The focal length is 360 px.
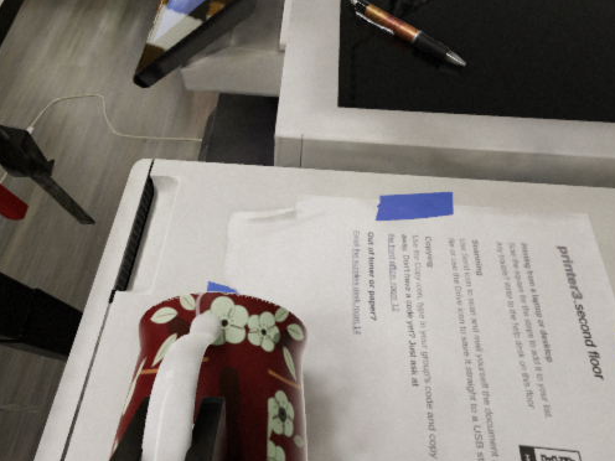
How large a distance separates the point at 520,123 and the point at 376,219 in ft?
0.505

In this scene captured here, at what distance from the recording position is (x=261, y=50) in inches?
15.75

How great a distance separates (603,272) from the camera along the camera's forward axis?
28.4 cm

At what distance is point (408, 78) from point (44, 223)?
1.513 meters

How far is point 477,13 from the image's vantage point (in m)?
0.398

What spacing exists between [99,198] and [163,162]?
132.9 cm

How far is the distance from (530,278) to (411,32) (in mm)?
246

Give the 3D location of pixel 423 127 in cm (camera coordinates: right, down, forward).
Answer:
(9.6, -8.7, 32.2)

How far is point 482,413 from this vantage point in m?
0.231

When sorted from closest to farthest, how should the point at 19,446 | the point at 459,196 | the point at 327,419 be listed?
the point at 327,419 → the point at 459,196 → the point at 19,446

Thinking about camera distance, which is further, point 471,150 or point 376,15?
point 376,15

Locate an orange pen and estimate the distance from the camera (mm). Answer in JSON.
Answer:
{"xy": [407, 32], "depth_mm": 364}

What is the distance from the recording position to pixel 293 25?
378mm

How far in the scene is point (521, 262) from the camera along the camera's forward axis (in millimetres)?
283

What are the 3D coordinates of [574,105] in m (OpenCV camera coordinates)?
(0.227, -0.106, 0.340)

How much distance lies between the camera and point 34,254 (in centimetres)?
127.6

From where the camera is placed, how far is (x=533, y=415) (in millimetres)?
233

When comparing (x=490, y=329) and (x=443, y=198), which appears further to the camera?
(x=443, y=198)
